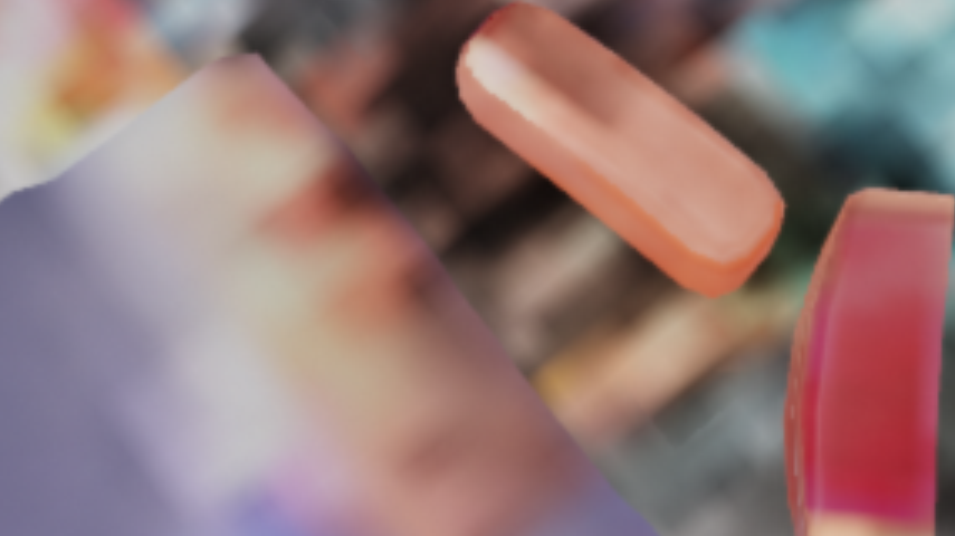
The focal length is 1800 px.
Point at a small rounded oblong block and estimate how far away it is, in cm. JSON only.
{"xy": [648, 165], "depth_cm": 15.7}
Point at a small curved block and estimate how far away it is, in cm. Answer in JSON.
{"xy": [859, 470], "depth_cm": 15.1}
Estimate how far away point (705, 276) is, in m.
0.159
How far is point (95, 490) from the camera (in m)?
0.173
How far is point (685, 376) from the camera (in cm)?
16.9
